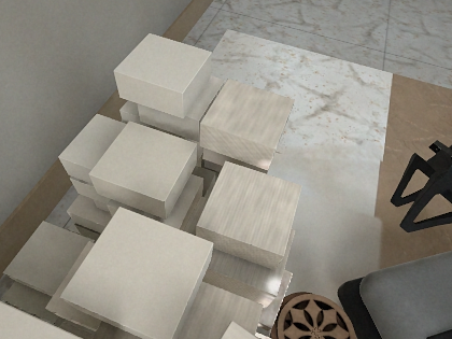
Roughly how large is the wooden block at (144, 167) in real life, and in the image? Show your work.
Actual span ≈ 10.8 cm
Edge pixels: (104, 153), (186, 183)
Apparent span = √((186 − 104)² + (183 − 153)²) = 87 px
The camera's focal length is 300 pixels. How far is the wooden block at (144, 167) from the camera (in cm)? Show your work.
Distance = focal length × actual span / apparent span = 300 × 10.8 / 87 = 37.2 cm
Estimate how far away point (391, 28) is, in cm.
143.1
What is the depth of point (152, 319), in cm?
24.4
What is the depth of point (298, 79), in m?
1.184
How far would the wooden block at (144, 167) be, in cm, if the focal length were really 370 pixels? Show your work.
Distance = focal length × actual span / apparent span = 370 × 10.8 / 87 = 45.9 cm
